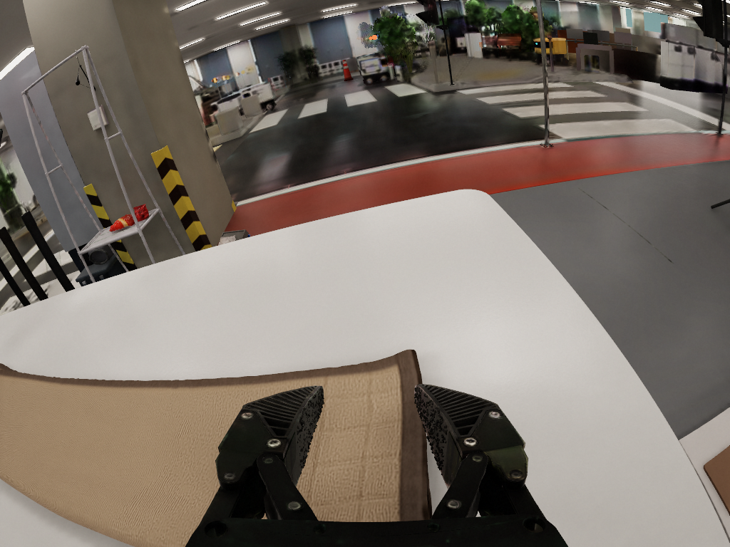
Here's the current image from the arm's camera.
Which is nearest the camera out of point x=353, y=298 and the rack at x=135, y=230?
point x=353, y=298
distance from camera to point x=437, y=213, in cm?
47.6 cm
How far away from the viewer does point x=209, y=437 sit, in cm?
24.5 cm
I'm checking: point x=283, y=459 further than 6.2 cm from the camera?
yes
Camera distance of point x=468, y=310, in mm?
320 mm
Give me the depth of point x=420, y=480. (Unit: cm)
18.4 cm
